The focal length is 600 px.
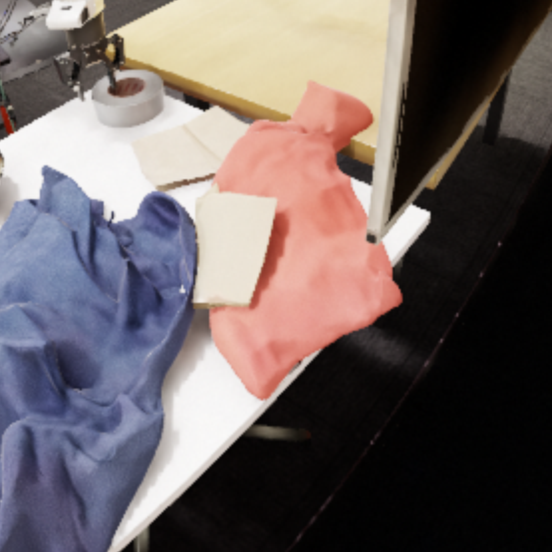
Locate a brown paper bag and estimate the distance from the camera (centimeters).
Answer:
[230, 258], 79.8 centimeters

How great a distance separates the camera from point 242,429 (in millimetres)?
714

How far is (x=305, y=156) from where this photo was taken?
0.914m

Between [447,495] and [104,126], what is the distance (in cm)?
111.4

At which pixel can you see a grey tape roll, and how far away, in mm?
(126,106), 1079 mm

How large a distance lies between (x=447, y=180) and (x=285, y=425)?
1.092 m

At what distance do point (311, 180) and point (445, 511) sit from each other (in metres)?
0.875

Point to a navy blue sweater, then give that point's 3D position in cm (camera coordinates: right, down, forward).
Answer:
(58,311), at (-27.9, 5.4, 75.0)

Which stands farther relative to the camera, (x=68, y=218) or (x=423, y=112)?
(x=68, y=218)

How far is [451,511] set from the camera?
1.299 m

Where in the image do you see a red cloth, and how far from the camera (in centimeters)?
(317,220), 85.9 centimeters

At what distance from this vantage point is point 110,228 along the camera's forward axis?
2.969 ft

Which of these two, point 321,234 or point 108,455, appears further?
point 321,234

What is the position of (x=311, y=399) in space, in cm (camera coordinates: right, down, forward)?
(9.1, 31.5, 151.6)

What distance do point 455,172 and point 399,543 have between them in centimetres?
133.7

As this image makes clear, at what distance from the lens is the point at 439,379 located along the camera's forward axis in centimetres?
154.1

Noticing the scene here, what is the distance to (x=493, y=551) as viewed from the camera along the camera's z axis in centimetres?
122.4

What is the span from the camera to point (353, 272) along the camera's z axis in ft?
2.705

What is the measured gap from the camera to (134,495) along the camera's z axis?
633mm

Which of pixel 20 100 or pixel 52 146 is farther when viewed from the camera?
pixel 20 100

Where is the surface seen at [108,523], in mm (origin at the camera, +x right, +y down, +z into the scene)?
(-172, 272, 599)
